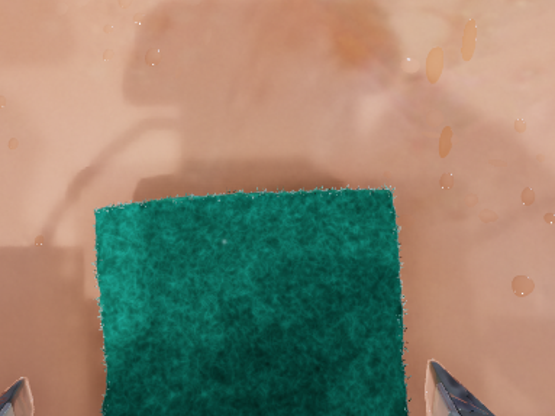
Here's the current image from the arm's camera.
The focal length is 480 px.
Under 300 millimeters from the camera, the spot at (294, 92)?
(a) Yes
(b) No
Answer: (a)
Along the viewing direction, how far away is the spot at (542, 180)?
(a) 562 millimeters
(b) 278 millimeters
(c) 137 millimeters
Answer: (c)
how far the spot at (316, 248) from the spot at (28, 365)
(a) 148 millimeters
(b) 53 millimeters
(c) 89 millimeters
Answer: (c)
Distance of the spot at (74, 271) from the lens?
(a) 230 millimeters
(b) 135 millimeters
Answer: (b)
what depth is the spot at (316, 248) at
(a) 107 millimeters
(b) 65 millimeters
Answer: (a)
